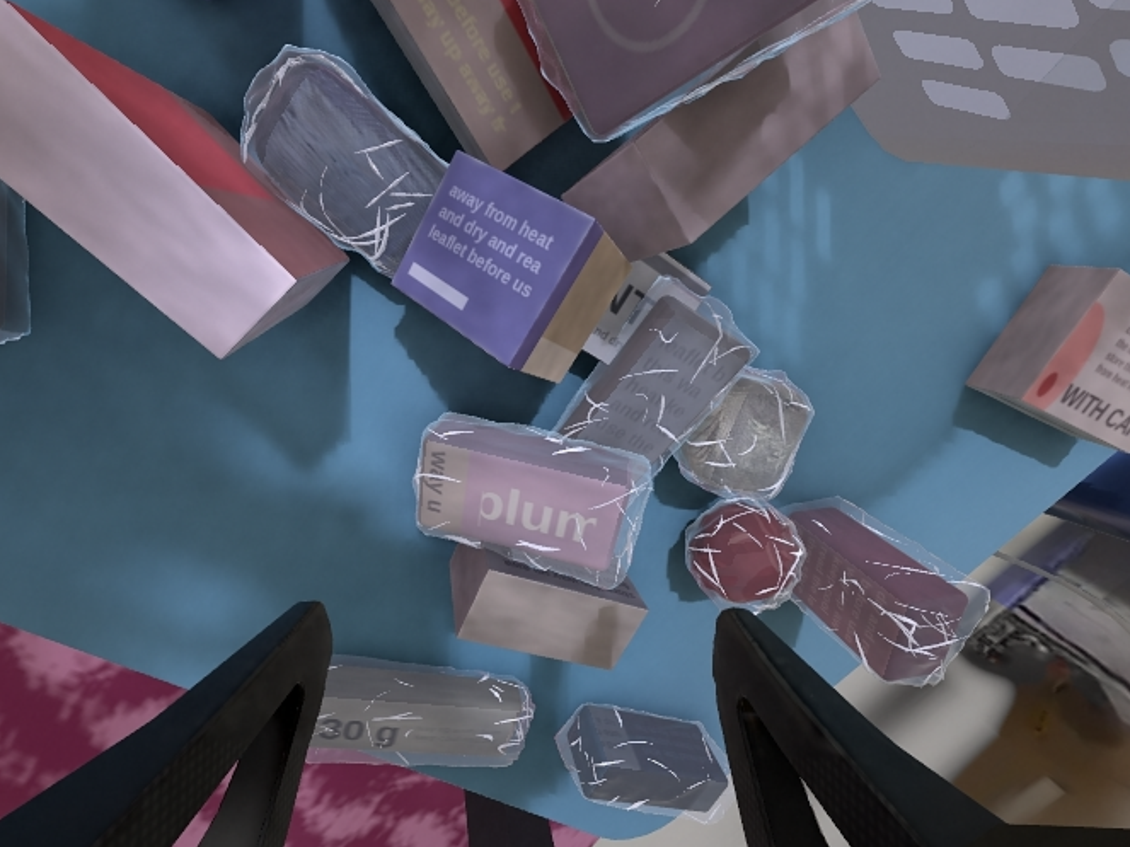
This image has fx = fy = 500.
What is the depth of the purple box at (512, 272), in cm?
12.6
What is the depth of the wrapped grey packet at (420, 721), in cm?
20.5
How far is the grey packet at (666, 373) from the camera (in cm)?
14.2
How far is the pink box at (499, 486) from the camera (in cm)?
14.4
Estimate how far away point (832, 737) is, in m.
0.065
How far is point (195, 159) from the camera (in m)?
0.084
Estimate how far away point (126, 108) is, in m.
0.074
